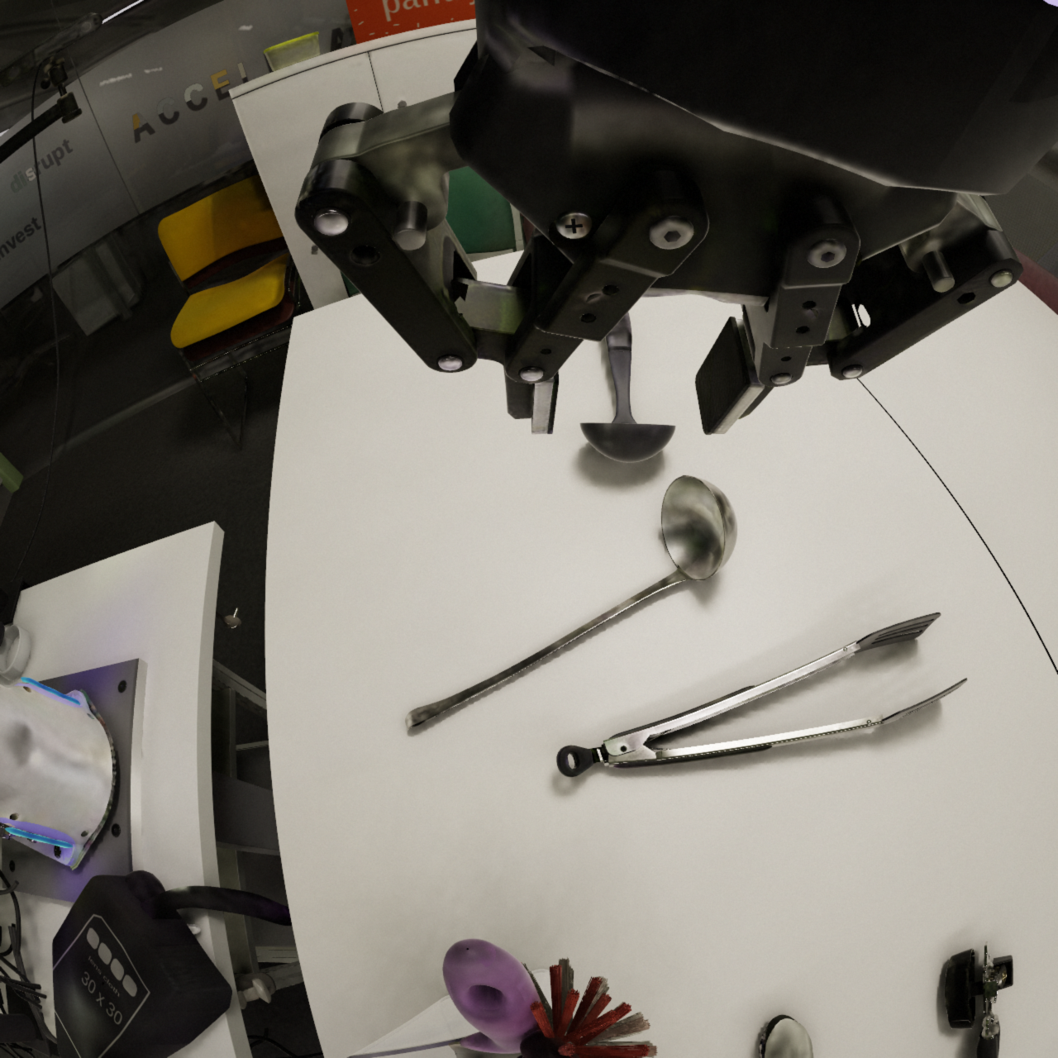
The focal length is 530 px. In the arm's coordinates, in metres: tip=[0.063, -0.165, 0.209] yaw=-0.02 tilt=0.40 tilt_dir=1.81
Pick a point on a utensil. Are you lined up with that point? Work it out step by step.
Utensil: pixel (704, 531)
Going straight down, the gripper lands at: (612, 688)
Gap right in the picture ≈ 0.099 m
Gap up in the picture ≈ 0.133 m
Picture right, in the arm's axes = (cos(yaw), sin(yaw)) = (cos(-0.02), sin(-0.02)) = (1.000, -0.020)
Picture up, in the arm's axes = (-sin(yaw), cos(yaw)) = (0.020, 1.000)
Move = gap right · picture right + gap up · picture up = 0.099 · (1.000, -0.020) + 0.133 · (0.020, 1.000) = (0.102, 0.131) m
New position = tip + move = (0.063, -0.165) + (0.102, 0.131) = (0.165, -0.034) m
Distance to move = √(0.102² + 0.131²) = 0.166 m
Lined up (within 0.02 m)? 0.166 ≥ 0.02, so no
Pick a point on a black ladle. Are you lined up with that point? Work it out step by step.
Black ladle: pixel (640, 439)
Going straight down, the gripper lands at: (612, 688)
Gap right in the picture ≈ 0.050 m
Gap up in the picture ≈ 0.214 m
Picture right, in the arm's axes = (cos(yaw), sin(yaw)) = (cos(-0.02), sin(-0.02)) = (1.000, -0.020)
Picture up, in the arm's axes = (-sin(yaw), cos(yaw)) = (0.020, 1.000)
Move = gap right · picture right + gap up · picture up = 0.050 · (1.000, -0.020) + 0.214 · (0.020, 1.000) = (0.054, 0.213) m
New position = tip + move = (0.063, -0.165) + (0.054, 0.213) = (0.117, 0.048) m
Distance to move = √(0.054² + 0.213²) = 0.220 m
Lined up (within 0.02 m)? 0.220 ≥ 0.02, so no
